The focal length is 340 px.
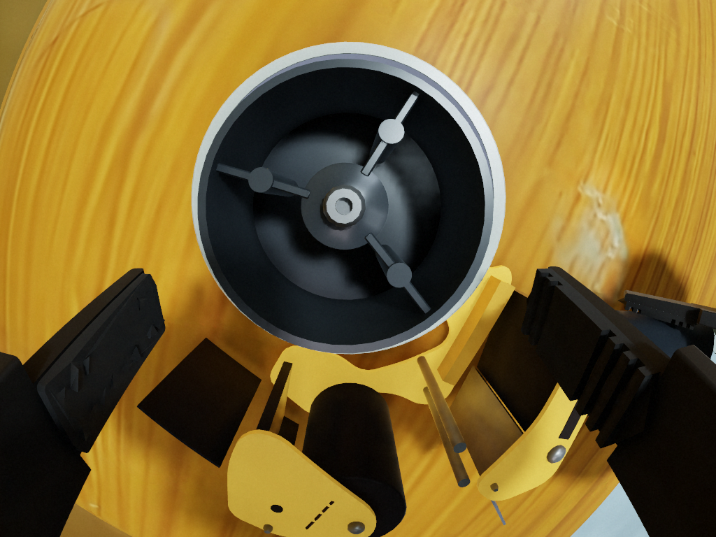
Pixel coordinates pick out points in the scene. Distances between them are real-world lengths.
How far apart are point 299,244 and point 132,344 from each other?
77mm

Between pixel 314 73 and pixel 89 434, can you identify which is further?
pixel 314 73

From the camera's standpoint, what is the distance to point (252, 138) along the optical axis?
0.094 meters

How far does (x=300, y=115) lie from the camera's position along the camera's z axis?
107 mm

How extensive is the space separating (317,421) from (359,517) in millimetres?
43

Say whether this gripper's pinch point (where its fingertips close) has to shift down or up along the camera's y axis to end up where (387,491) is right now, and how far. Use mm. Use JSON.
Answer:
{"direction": "down", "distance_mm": 60}

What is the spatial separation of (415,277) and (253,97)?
79 mm

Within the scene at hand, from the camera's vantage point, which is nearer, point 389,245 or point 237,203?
point 237,203

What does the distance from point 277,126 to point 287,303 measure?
0.188 ft

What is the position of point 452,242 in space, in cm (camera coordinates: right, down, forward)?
(3.0, -0.8, 10.4)

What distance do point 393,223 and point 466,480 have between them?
0.092 metres

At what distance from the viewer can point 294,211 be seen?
12.3 centimetres

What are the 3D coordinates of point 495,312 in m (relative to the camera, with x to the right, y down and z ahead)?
(0.056, 0.018, 0.132)

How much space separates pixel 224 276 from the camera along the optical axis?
83mm

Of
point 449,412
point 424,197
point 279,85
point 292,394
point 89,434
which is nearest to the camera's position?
point 89,434

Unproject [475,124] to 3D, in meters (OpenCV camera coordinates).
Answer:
(0.031, -0.038, 0.081)

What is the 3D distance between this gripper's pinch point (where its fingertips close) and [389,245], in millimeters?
61

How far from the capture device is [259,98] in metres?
0.076

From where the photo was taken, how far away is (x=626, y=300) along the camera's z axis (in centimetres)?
11.9

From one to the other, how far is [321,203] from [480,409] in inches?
4.01

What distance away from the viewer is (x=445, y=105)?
0.250 feet

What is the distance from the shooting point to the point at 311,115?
0.112 meters

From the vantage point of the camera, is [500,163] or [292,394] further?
[292,394]

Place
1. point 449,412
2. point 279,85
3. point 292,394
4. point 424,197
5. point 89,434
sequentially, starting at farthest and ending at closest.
point 292,394
point 424,197
point 449,412
point 279,85
point 89,434

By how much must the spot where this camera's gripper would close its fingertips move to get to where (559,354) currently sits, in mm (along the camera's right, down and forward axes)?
(41, 10, -12)

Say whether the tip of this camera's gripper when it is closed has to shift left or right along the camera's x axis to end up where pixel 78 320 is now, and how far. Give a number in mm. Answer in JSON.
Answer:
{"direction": "left", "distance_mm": 46}

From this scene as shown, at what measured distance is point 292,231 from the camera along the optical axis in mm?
125
